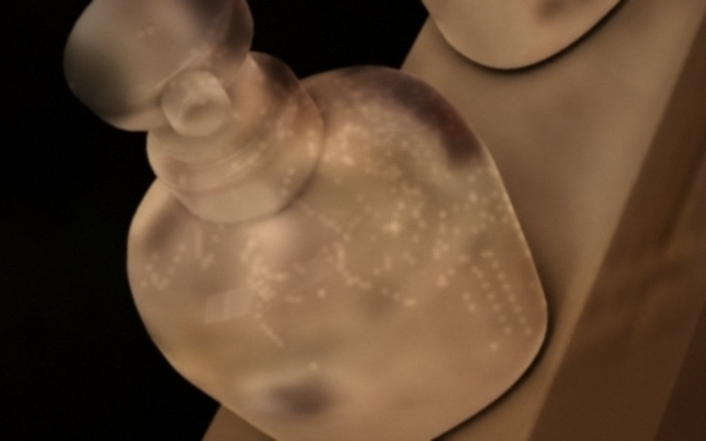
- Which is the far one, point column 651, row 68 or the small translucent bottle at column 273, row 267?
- point column 651, row 68
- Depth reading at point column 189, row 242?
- 22.7 cm
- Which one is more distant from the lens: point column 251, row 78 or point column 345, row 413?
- point column 345, row 413
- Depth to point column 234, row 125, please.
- 20.7 cm
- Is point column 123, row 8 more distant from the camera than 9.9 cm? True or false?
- true
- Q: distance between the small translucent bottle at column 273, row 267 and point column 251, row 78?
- 4.0 cm
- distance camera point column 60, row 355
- 34.0 cm
